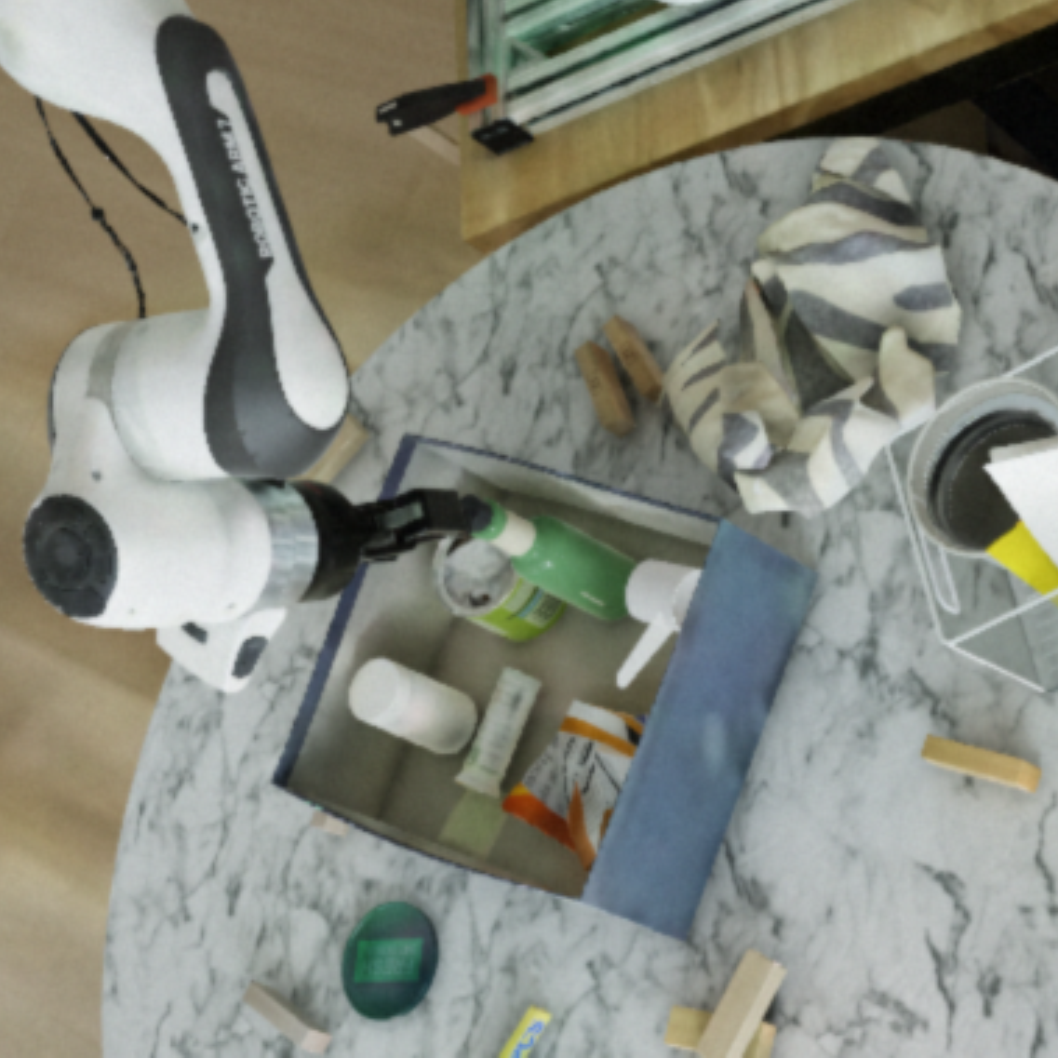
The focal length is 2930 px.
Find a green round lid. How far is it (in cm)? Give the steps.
Position in the image: (395, 953)
Endpoints: (389, 901), (389, 1021)
Apparent size = 1021 - 901 = 120 px
Real size ≈ 8.6 cm
Distance = focal length · real size / apparent size = 2930 · 8.6 / 120 = 210.0 cm
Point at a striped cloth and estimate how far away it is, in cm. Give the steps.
Position in the image: (827, 372)
Endpoints: (726, 481), (923, 223)
Apparent size = √((923 - 726)² + (481 - 223)²) = 325 px
Real size ≈ 23.3 cm
Distance = focal length · real size / apparent size = 2930 · 23.3 / 325 = 210.1 cm
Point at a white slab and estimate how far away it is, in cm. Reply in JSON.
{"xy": [1051, 481], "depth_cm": 165.7}
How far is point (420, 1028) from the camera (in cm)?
205.2
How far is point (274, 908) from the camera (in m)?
2.173
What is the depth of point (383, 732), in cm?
213.3
